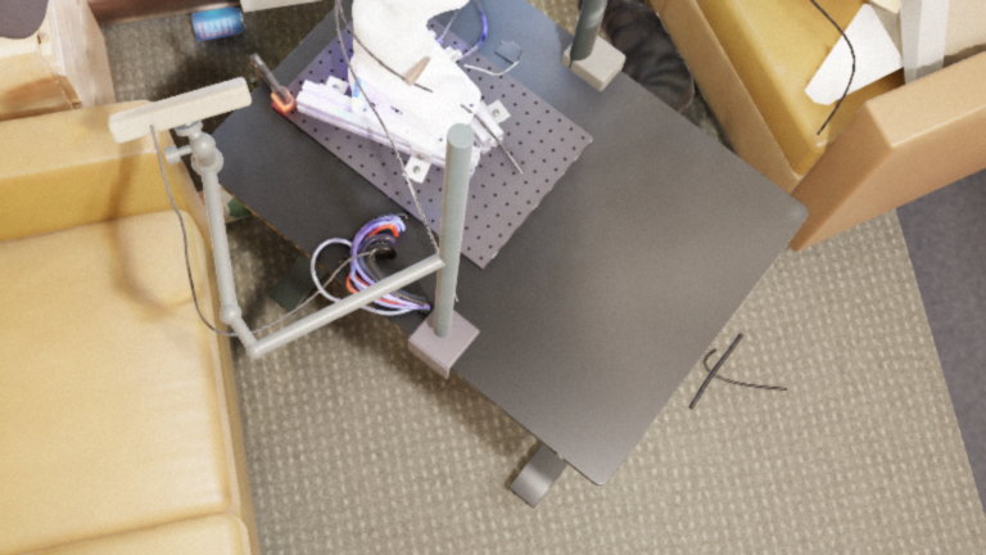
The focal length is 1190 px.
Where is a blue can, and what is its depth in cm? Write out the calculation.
Location: (225, 25)
Endpoints: (191, 28), (242, 19)
Size in the image = √((242 − 191)² + (28 − 19)²) = 52 px
Physical size ≈ 12.0 cm
Distance from the camera = focal length × physical size / size in the image = 1190 × 12.0 / 52 = 274.6 cm
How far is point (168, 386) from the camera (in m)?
2.14
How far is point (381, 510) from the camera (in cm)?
256.2
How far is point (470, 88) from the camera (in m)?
1.96
